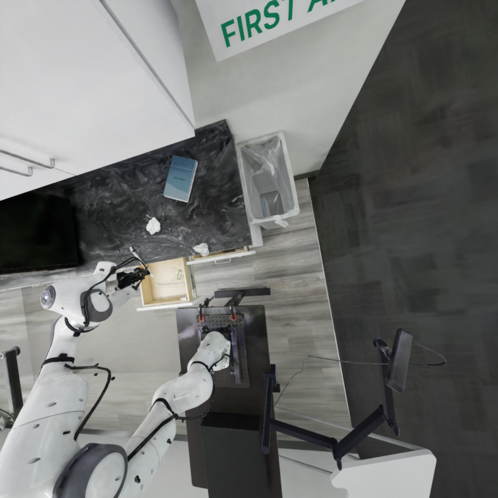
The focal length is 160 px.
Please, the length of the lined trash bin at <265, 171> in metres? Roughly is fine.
0.49 m
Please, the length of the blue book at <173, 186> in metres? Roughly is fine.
0.23 m
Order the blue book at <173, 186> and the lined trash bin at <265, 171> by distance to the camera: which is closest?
the blue book
